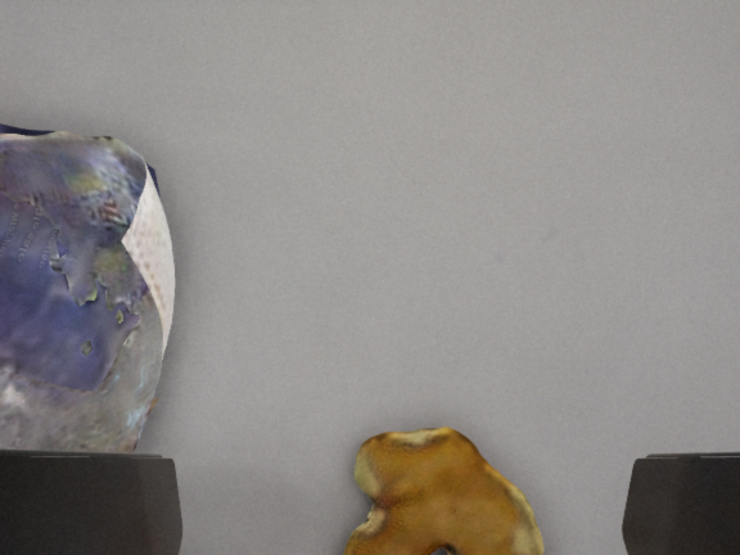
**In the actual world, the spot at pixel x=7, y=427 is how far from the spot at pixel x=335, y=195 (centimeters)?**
8.1

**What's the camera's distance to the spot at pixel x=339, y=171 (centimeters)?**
21.8

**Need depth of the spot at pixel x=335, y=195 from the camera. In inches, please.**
8.5

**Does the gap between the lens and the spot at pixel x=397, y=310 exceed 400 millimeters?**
No

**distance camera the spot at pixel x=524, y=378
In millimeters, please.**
204

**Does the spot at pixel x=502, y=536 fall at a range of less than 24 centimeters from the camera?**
Yes

